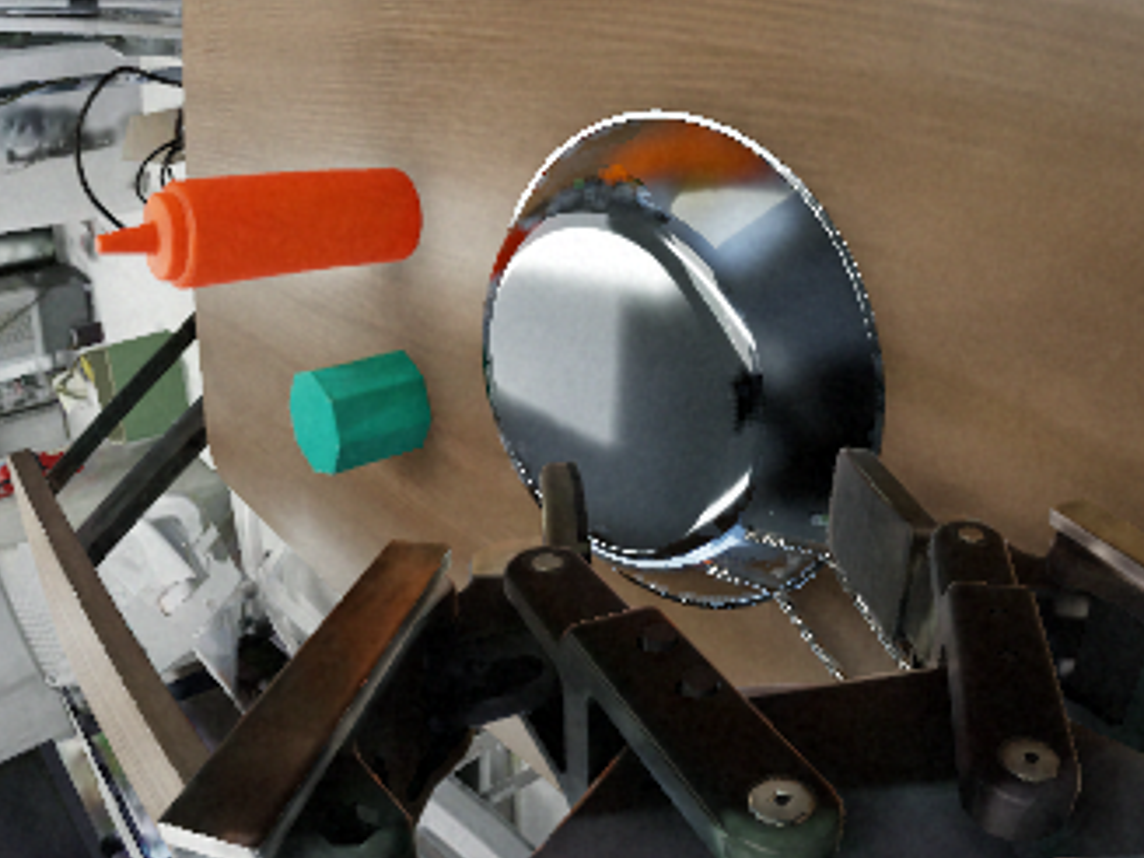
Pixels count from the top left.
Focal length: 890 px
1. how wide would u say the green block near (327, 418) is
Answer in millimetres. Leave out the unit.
52
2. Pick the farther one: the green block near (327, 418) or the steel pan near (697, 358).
green block
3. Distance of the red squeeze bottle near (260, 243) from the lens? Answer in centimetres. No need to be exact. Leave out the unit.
26
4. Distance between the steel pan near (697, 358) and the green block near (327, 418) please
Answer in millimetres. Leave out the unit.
156
